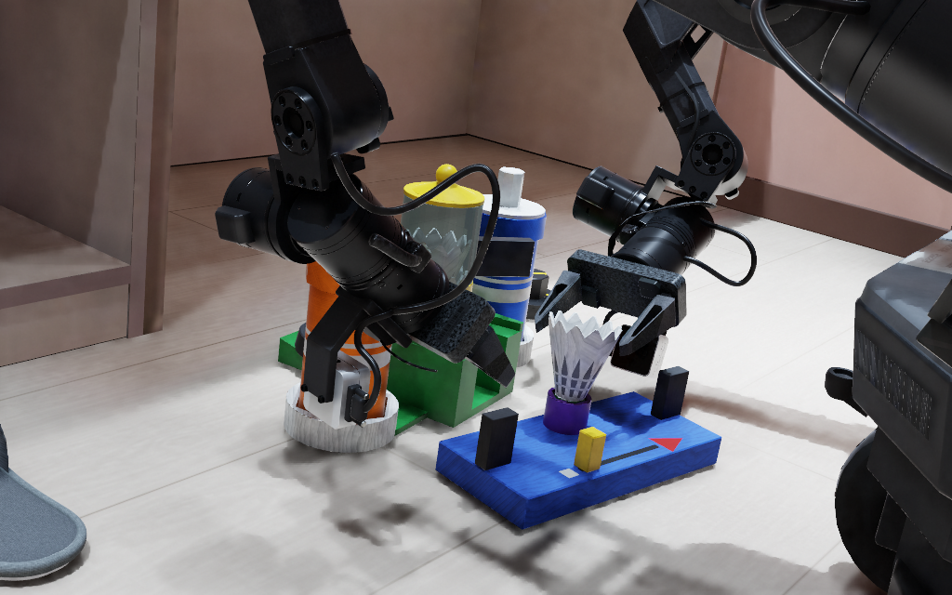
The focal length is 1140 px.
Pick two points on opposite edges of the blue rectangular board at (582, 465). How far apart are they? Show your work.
Real size: about 9.6 cm
Endpoints: (560, 399), (596, 504)
Apparent size = sqrt((596 - 560)^2 + (504 - 399)^2) = 111 px
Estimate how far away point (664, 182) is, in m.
1.099
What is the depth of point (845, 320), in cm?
148.2
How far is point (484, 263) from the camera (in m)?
1.064
